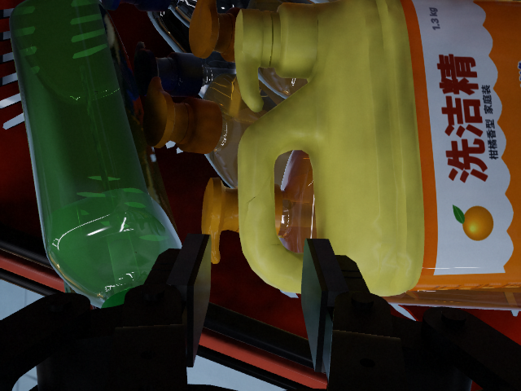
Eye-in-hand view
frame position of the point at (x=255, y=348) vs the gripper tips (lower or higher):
Lower
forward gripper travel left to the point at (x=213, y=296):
19.6 centimeters
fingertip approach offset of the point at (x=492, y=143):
8.5 centimeters
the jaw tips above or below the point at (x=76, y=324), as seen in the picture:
Above
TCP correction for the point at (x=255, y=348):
Left: 0.2 centimeters, down: 13.6 centimeters
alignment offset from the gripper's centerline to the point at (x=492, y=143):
Right: 10.3 centimeters, up: 2.2 centimeters
